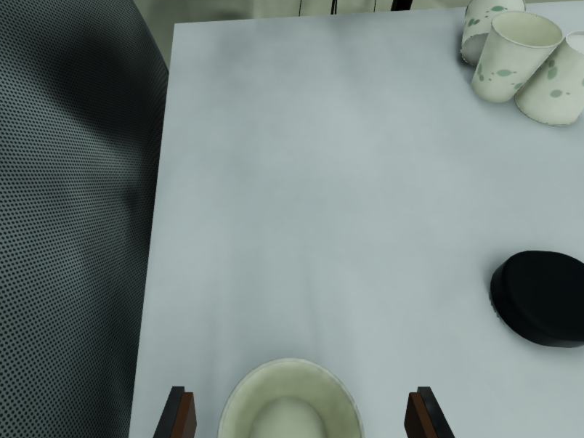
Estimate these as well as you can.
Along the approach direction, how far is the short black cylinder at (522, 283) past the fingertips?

157 mm.

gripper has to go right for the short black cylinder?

yes

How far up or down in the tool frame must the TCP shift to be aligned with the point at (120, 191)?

The up/down offset of the point at (120, 191) from the tool axis, in the tool frame, is 25 mm down.

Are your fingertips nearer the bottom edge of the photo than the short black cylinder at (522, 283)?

Yes.

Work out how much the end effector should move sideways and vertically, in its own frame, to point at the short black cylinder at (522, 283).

It's 184 mm right and 66 mm down in the gripper's frame.

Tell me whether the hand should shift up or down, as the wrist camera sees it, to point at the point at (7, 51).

Up, in the image.

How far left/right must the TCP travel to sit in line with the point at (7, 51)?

For the point at (7, 51): 199 mm left.

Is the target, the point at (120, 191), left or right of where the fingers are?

Left, that's it.

